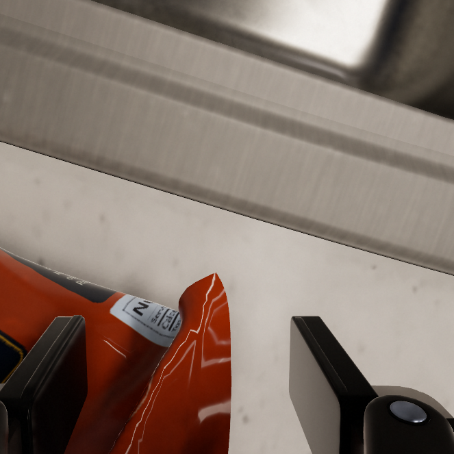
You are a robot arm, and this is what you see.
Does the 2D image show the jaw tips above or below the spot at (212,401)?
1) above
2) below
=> 1
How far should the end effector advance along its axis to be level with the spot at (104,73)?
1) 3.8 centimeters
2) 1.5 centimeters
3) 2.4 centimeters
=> 1
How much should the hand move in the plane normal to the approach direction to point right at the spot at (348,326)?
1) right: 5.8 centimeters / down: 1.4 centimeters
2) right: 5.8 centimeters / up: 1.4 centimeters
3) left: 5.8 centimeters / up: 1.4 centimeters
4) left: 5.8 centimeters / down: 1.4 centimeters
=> 1
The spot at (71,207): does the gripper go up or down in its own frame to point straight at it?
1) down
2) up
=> 2
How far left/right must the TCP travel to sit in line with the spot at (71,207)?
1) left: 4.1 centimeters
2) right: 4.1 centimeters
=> 1
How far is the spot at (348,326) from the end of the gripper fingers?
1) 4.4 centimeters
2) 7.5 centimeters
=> 2
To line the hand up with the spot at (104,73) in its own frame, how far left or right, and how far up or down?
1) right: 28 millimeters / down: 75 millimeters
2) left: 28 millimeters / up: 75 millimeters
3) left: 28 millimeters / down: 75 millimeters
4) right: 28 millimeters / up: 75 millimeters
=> 2
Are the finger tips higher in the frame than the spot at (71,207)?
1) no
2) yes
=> 1
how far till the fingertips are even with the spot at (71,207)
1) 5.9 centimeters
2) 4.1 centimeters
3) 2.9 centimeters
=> 2
